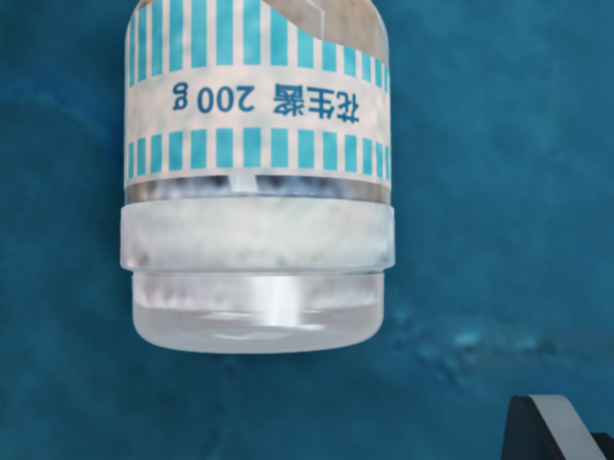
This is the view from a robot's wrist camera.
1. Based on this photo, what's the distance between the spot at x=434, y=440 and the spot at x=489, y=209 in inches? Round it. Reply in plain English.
Around 3 in.
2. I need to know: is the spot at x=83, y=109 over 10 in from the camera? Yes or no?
no
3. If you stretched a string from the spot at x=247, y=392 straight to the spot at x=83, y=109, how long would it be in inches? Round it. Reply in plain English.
Around 4 in, point to point.
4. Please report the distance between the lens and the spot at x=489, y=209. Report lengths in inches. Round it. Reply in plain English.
It's about 8 in away.
